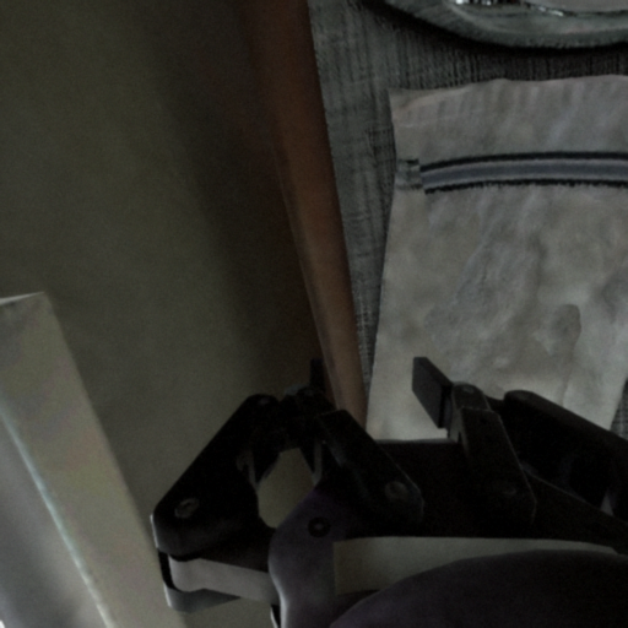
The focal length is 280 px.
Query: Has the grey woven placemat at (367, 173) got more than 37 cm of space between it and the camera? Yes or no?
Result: No
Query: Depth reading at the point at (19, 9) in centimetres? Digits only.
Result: 11.6
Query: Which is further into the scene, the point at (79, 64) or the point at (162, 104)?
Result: point at (162, 104)
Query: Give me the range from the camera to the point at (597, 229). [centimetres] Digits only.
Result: 15.9
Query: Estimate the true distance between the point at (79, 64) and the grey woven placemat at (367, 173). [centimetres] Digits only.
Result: 15.7
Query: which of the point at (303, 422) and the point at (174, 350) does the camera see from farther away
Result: point at (174, 350)
